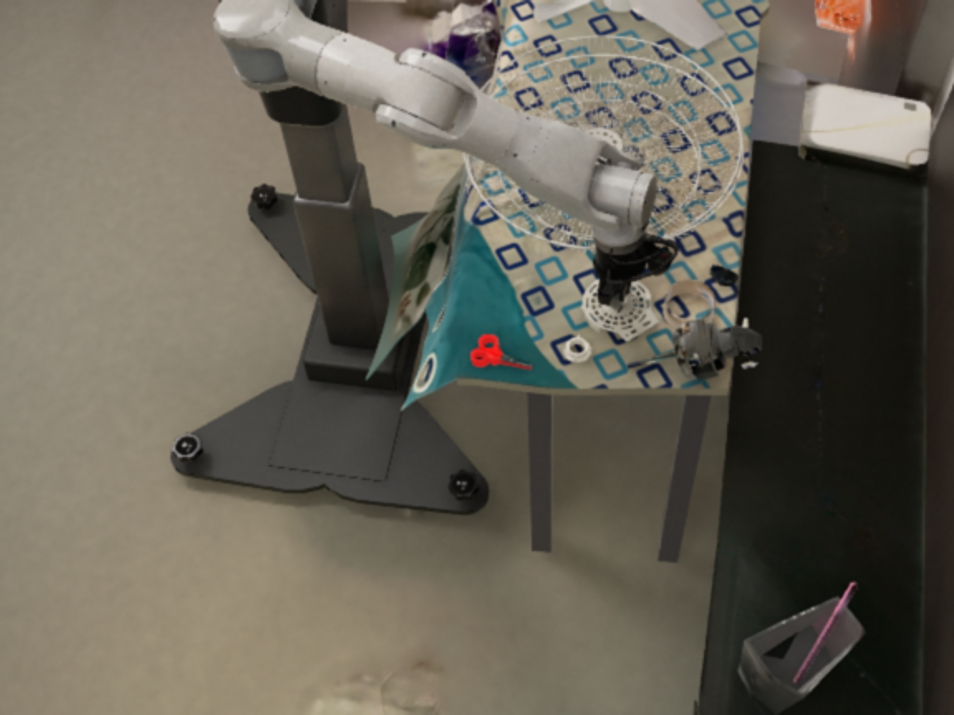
**Question:** How much is the width of the white rectangular box located at column 870, row 124? (Unit: m)
**Answer:** 0.23

**Question:** The red scissors located at column 492, row 353 — depth? (Unit: m)
**Answer:** 2.07

**Question:** At what distance from the camera does the grey fan motor located at column 706, row 351 appear? (Unit: m)
**Answer:** 1.96

**Question:** When you look at this photo, can you tell me which of the two, the grey basket located at column 777, row 674 or the white rectangular box located at column 870, row 124, is positioned farther away from the camera that took it?
**Answer:** white rectangular box

